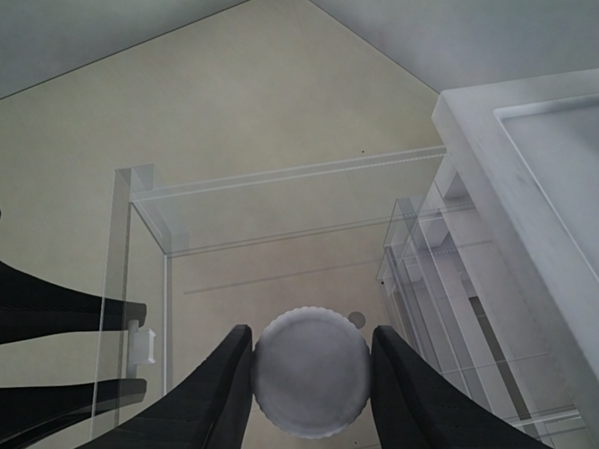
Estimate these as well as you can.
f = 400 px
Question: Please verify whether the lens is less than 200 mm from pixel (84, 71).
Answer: No

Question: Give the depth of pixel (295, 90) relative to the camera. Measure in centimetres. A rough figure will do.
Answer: 55 cm

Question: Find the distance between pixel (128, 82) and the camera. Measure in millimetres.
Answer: 566 mm

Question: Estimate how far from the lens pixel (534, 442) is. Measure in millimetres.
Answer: 67 mm

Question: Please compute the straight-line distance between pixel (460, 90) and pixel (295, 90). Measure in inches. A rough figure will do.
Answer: 15 in

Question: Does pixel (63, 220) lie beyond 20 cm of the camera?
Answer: Yes

